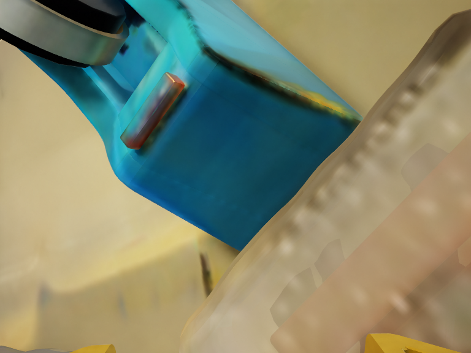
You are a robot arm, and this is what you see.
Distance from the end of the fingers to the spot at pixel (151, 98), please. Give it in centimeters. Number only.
8.5

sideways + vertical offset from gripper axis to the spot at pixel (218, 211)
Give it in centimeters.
left by 0.6 / down by 1.6

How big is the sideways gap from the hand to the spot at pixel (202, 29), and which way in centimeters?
left by 1.1

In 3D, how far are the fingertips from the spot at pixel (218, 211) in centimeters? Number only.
9.1

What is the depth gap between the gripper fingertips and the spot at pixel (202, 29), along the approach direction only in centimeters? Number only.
9.2

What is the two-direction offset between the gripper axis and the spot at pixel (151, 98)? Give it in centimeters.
left by 2.6 / up by 3.3

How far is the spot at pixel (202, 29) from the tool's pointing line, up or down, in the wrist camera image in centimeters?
up by 5.2

